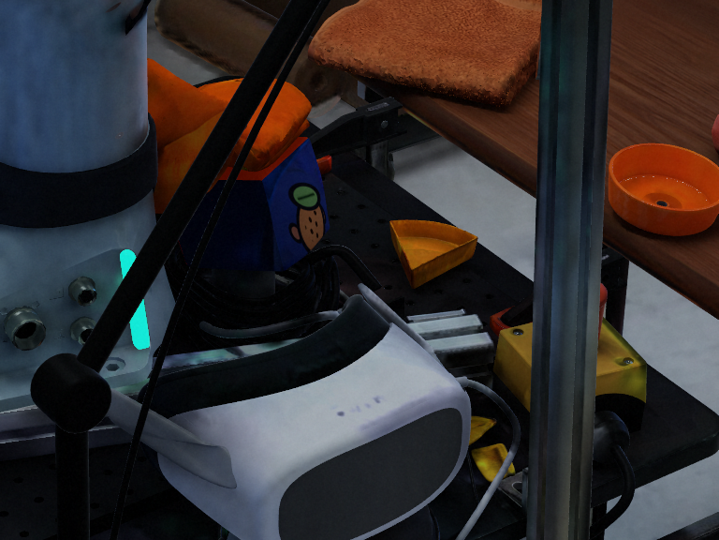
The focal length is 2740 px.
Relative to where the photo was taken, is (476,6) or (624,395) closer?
(624,395)

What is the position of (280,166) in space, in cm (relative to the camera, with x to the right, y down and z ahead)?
(-5.2, -6.8, 180.5)

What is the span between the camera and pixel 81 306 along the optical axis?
1.740m

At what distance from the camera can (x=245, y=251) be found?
1824 mm

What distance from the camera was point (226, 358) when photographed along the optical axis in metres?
1.782

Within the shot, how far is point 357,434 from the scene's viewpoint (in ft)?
5.221

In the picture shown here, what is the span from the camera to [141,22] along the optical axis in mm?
1681

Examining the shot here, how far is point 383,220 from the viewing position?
79.36 inches

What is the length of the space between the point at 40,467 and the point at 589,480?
34.9 cm

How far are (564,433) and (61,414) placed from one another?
1.176 feet

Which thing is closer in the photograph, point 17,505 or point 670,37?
point 17,505

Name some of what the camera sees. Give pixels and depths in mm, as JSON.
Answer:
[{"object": "white headset", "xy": [289, 443], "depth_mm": 1583}, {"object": "orange pan", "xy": [651, 184], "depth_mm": 2030}, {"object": "clamp", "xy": [376, 118], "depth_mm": 2080}, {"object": "yellow wedge tray", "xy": [428, 258], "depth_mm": 1957}]

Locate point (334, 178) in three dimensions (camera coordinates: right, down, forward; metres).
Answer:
(-0.019, -0.069, 2.065)

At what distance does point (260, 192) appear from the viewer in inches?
70.62

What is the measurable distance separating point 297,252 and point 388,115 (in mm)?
288

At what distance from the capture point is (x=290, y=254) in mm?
1822

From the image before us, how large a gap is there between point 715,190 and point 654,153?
54 mm

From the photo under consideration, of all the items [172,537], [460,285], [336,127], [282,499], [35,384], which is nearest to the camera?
[35,384]
